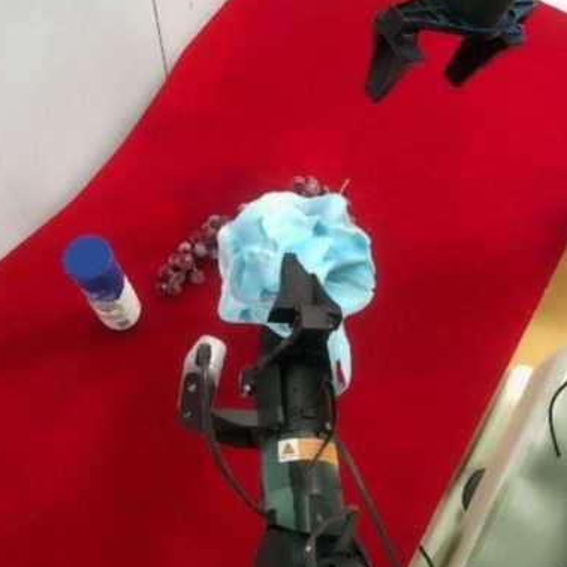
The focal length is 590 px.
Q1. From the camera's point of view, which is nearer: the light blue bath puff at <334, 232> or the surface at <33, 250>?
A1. The light blue bath puff at <334, 232>.

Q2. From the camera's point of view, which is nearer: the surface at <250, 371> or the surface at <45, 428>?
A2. The surface at <250, 371>.

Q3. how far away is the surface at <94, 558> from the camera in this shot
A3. 0.627 metres.

